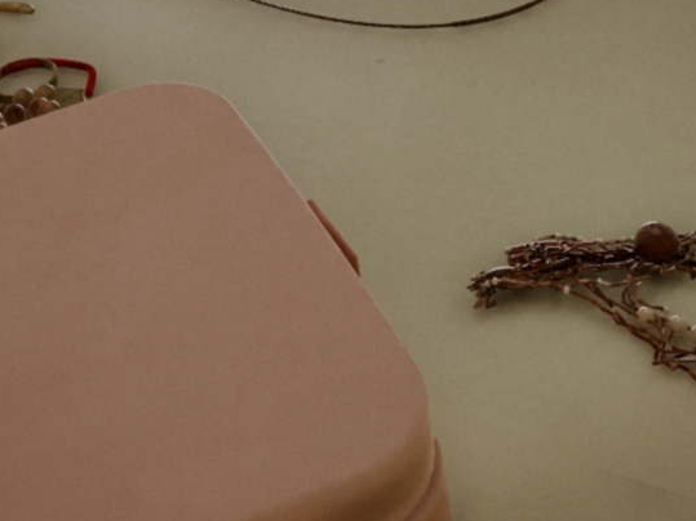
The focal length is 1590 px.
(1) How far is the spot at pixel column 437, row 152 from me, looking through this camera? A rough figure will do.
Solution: 18 inches
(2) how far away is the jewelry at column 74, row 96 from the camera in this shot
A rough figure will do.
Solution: 20 inches
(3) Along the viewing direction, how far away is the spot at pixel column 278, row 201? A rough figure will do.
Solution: 15 inches
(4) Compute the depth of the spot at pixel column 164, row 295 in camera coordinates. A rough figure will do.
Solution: 14 inches
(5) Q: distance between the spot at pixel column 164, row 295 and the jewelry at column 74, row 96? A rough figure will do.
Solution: 7 inches
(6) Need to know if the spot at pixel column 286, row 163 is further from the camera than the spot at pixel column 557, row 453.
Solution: yes
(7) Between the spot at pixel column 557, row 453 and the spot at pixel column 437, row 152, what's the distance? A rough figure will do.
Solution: 5 inches
